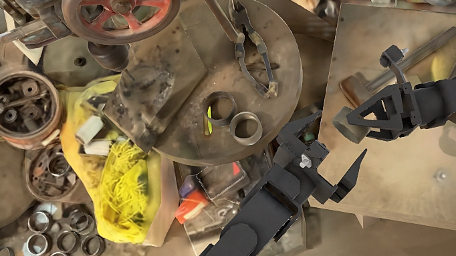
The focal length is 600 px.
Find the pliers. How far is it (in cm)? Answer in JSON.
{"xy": [238, 18], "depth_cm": 119.9}
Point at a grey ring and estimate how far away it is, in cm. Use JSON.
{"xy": [338, 120], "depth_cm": 91.0}
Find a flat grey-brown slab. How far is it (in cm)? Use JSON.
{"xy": [153, 71], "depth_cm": 113.3}
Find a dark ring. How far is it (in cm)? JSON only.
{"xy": [208, 102], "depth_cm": 113.9}
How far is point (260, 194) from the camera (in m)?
0.843
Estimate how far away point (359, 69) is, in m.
1.423
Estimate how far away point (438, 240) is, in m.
1.639
